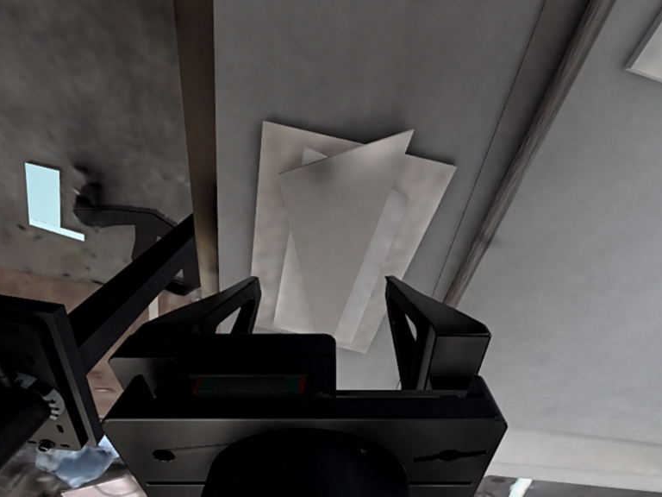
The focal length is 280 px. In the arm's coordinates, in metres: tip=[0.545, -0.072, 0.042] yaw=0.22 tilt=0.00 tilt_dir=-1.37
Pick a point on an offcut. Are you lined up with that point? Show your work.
Offcut: at (317, 216)
Spot straight below the gripper: (325, 253)
Error right in the picture ≈ -0.005 m
Error up in the picture ≈ 0.029 m
Picture right, in the arm's axes = (cos(yaw), sin(yaw)) = (cos(0.22), sin(0.22)) = (0.976, 0.218)
Picture up, in the arm's axes = (-sin(yaw), cos(yaw)) = (-0.218, 0.976)
Move = error right · picture right + error up · picture up = -0.005 · (0.976, 0.218) + 0.029 · (-0.218, 0.976) = (-0.011, 0.027) m
Goal = tip + move = (0.545, -0.072) + (-0.011, 0.027) = (0.534, -0.045) m
Distance to move = √((-0.011)² + 0.027²) = 0.029 m
Lined up (within 0.02 m)? 0.029 ≥ 0.02, so no
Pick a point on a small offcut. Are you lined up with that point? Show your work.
Small offcut: at (392, 203)
Spot straight below the gripper: (325, 253)
Error right in the picture ≈ 0.046 m
Error up in the picture ≈ 0.036 m
Picture right, in the arm's axes = (cos(yaw), sin(yaw)) = (cos(0.22), sin(0.22)) = (0.976, 0.218)
Picture up, in the arm's axes = (-sin(yaw), cos(yaw)) = (-0.218, 0.976)
Move = error right · picture right + error up · picture up = 0.046 · (0.976, 0.218) + 0.036 · (-0.218, 0.976) = (0.037, 0.045) m
Goal = tip + move = (0.545, -0.072) + (0.037, 0.045) = (0.582, -0.027) m
Distance to move = √(0.037² + 0.045²) = 0.058 m
Lined up (within 0.02 m)? 0.058 ≥ 0.02, so no
